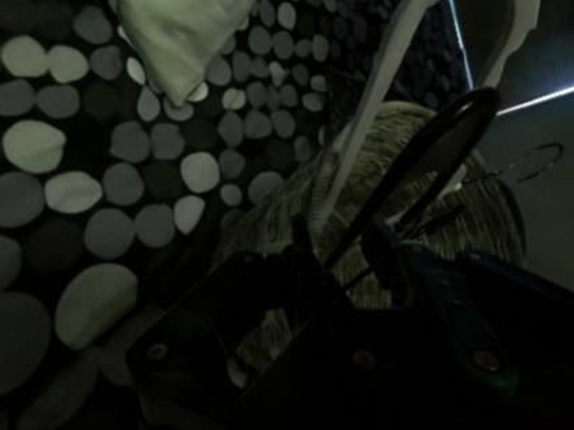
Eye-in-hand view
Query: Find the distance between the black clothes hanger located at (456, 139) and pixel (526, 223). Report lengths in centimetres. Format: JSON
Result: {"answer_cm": 122}
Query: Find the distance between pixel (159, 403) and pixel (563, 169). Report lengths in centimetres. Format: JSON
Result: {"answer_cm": 129}
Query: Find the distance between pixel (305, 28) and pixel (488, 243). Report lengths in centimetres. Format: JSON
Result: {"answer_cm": 47}
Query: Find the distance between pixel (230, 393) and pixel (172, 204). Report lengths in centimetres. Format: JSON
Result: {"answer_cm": 35}
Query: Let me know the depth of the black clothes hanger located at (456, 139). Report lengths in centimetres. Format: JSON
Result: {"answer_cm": 13}
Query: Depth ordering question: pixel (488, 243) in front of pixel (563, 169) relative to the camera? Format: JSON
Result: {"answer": true}
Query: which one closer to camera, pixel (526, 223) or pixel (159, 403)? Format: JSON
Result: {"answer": "pixel (159, 403)"}
